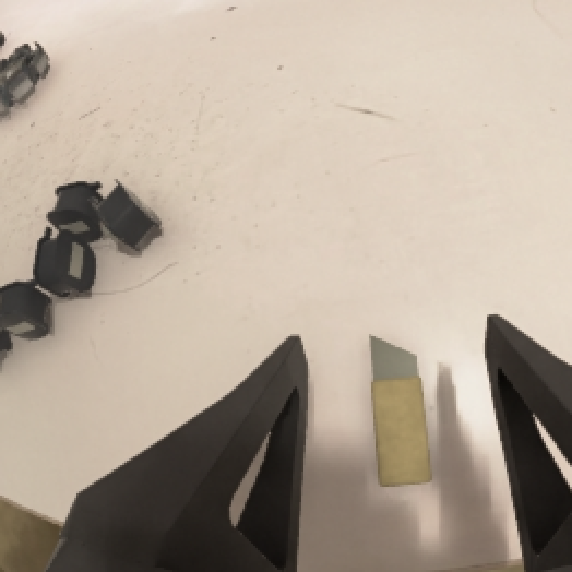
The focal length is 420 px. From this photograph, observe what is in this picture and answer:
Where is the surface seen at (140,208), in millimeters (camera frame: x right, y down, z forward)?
(-71, -35, 192)

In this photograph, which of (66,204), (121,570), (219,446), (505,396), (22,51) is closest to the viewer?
(121,570)

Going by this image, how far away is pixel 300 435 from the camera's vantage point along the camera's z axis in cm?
10.7

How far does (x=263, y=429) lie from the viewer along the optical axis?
0.083m

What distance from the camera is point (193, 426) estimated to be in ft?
0.241

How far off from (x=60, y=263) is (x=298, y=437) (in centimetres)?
15.2

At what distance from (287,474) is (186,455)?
0.042 metres

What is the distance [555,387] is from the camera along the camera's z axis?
59mm

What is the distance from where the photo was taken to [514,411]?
3.45 inches

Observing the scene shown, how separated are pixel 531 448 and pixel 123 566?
8.7 cm

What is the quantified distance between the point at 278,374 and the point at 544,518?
7.0 cm

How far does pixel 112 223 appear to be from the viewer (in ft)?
0.625

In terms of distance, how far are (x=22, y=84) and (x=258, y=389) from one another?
1.207 feet

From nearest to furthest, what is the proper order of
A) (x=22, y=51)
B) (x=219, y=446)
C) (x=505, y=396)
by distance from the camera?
(x=219, y=446) → (x=505, y=396) → (x=22, y=51)

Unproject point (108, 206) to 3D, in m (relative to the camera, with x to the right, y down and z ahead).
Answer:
(-0.090, -0.036, 0.194)

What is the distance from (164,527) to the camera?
0.158 ft

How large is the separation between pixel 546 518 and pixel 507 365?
0.128 ft

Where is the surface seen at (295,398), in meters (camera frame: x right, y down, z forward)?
(0.002, 0.030, 0.109)

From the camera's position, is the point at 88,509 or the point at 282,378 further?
the point at 282,378

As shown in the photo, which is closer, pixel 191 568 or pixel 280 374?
pixel 191 568

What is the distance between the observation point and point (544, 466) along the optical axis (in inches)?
3.07

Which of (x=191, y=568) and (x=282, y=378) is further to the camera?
(x=282, y=378)

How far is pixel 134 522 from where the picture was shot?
0.049 m
